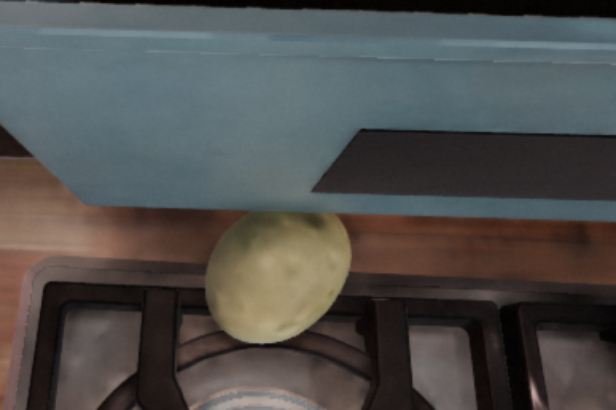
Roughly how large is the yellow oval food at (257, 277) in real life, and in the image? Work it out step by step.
True size ≈ 3.7 cm
Edges: (205, 277), (346, 277)
Size in the image = 346 − 205 = 141 px
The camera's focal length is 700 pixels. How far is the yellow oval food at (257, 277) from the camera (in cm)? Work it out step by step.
Distance from the camera = focal length × true size / size in the image = 700 × 3.7 / 141 = 18.4 cm
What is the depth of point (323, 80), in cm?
9.5
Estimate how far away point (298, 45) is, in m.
0.079
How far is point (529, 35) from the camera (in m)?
0.078
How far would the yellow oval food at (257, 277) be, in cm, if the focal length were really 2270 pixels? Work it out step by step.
Distance from the camera = focal length × true size / size in the image = 2270 × 3.7 / 141 = 59.6 cm
